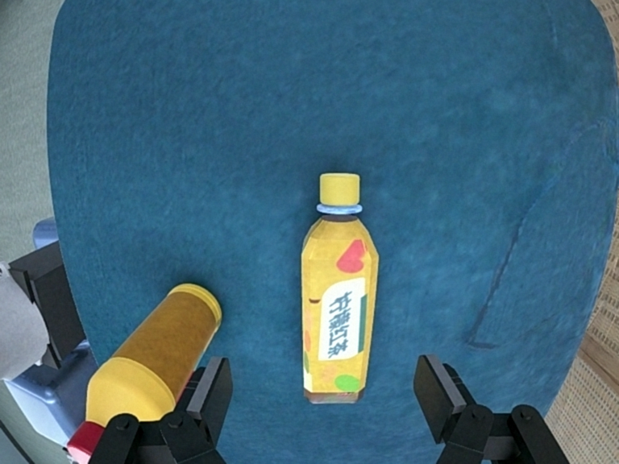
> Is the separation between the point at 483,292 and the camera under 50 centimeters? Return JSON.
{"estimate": true}
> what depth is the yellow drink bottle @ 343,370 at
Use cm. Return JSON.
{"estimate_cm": 23.5}
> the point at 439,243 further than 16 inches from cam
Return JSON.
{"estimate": false}
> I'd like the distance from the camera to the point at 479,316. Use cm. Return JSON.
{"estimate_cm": 28.1}
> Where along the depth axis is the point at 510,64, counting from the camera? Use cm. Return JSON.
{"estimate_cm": 21.1}
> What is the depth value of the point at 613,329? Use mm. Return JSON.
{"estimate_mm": 289}
